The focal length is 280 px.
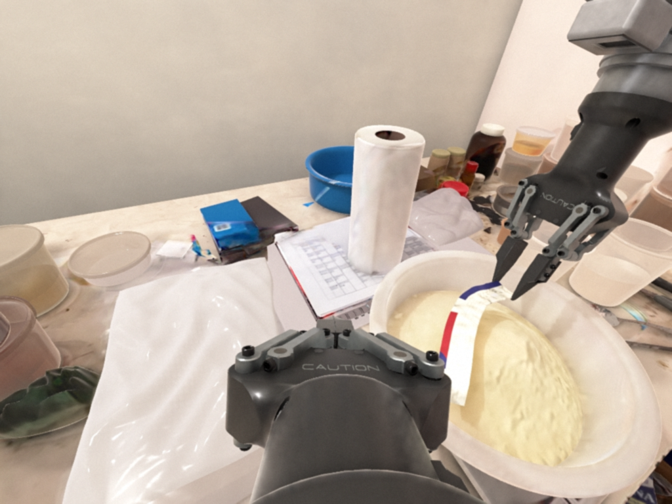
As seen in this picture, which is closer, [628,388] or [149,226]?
[628,388]

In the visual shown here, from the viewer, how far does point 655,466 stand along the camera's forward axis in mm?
316

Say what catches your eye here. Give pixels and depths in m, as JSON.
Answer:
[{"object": "dark box", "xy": [274, 226], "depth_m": 0.574}, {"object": "orange container", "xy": [524, 144], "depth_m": 0.816}, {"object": "white paper roll", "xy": [389, 151], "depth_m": 0.363}, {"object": "white curved strip", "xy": [474, 301], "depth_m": 0.306}, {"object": "printed sheets", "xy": [335, 290], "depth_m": 0.468}]

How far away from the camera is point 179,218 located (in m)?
0.631

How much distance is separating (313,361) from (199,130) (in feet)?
2.823

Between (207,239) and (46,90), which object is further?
(46,90)

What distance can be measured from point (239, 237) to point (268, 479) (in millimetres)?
489

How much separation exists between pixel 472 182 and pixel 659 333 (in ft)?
1.587

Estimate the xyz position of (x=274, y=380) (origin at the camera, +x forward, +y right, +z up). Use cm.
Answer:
(10.6, -2.3, -4.9)

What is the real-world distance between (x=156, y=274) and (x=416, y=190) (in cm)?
65.4

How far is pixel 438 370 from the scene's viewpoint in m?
0.113

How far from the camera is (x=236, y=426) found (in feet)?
0.349

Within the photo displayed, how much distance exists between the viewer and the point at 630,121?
22.3cm

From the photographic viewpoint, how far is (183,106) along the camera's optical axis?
29.23 inches

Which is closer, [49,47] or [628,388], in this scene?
[628,388]

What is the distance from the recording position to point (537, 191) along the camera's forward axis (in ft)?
0.937

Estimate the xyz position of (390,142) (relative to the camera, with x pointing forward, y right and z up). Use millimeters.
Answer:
(376, 74, 148)

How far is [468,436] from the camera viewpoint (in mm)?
214
